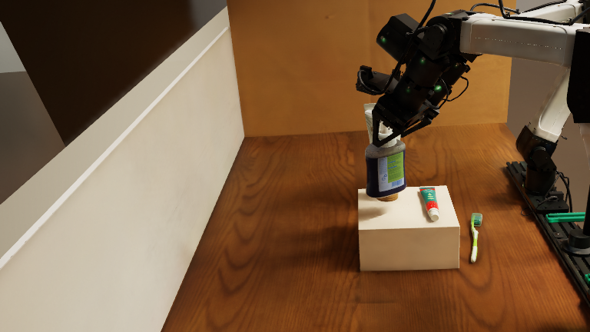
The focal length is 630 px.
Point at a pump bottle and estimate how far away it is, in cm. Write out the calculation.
Pixel: (382, 170)
Opposite edges: (366, 169), (404, 168)
Size in pixels = sqrt((404 - 366)**2 + (169 - 168)**2) = 38 px
Physical size ~ 7.5 cm
Depth = focal length * physical size / size in pixels = 630 * 7.5 / 38 = 124.3 cm
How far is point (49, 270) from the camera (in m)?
0.735
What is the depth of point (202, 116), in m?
1.506
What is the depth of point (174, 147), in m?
1.264
